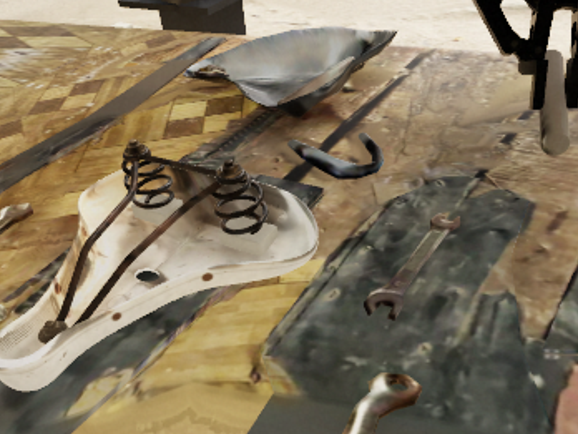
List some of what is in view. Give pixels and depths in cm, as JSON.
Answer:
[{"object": "white bicycle seat", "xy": [123, 228], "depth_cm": 53.2}, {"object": "long dark flat strip", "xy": [60, 142], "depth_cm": 71.5}]

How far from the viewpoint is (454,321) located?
0.42m

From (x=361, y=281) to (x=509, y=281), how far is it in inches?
3.89

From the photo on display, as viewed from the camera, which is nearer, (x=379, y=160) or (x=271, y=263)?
(x=271, y=263)

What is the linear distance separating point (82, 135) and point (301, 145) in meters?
0.28

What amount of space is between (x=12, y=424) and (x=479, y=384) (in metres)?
0.29

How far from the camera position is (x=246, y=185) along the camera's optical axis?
45.3 cm

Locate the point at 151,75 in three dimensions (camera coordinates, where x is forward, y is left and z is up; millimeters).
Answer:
(859, 192, 195)

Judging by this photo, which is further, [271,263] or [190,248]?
[190,248]

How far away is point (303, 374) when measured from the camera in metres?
0.39

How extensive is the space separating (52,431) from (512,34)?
1.497 ft

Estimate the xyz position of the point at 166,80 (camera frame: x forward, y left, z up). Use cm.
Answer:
(83.6, 16.6, 18.3)

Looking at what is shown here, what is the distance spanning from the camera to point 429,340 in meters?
0.40

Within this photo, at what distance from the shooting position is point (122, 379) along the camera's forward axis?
0.39 metres

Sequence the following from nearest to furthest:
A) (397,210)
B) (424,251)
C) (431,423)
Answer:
(431,423) < (424,251) < (397,210)

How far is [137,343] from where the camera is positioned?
1.367ft

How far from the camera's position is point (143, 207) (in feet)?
1.70

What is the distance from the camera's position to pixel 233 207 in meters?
0.52
